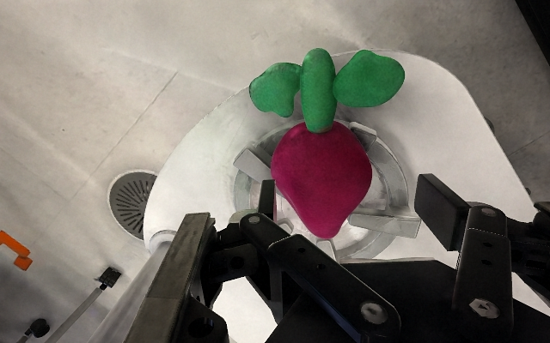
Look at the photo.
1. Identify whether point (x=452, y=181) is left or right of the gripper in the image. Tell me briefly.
To grasp point (x=452, y=181), the jaws have to slide right.
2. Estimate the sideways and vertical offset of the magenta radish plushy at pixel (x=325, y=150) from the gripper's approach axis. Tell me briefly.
It's 0.9 cm left and 1.8 cm up.
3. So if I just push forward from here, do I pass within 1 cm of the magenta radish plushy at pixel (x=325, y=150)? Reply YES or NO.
NO
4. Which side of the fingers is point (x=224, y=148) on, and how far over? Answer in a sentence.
The left/right gap between the gripper fingers and point (x=224, y=148) measures 7.6 cm left.
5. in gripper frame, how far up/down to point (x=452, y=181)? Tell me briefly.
The gripper should go 2.0 cm down.
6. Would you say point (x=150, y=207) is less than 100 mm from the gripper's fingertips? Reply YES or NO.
NO
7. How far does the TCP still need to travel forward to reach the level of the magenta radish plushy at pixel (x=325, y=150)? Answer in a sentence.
The along-axis distance from the fingertips to the magenta radish plushy at pixel (x=325, y=150) works out to 0.6 cm.
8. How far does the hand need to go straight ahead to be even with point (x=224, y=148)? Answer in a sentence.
Along where the gripper points, the separation between its tips and point (x=224, y=148) is 6.8 cm.
